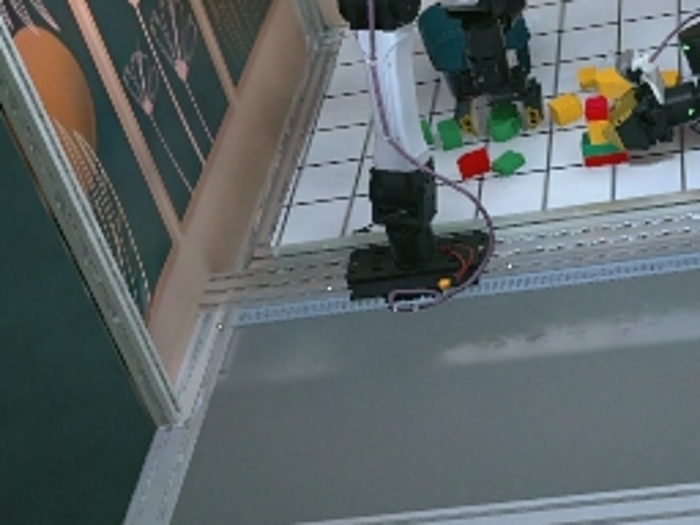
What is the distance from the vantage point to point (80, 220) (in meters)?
1.906

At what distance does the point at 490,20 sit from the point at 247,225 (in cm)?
51.9

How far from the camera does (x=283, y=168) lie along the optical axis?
2614 millimetres

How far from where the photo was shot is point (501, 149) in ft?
7.844

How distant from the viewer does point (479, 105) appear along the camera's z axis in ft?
8.225

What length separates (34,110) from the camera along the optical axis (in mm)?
1824

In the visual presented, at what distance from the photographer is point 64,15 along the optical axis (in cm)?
200.0

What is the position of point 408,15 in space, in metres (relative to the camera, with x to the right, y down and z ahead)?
(0.075, -0.318, 2.038)

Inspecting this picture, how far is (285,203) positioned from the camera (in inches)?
95.93

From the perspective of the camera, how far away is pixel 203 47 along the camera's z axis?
2430 mm

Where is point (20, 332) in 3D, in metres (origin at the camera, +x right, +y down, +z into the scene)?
(-0.750, 0.157, 3.779)

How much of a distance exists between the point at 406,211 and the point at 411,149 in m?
0.084

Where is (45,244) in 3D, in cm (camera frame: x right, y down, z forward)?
(-74.8, -4.6, 405.3)

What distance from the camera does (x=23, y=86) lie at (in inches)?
71.13
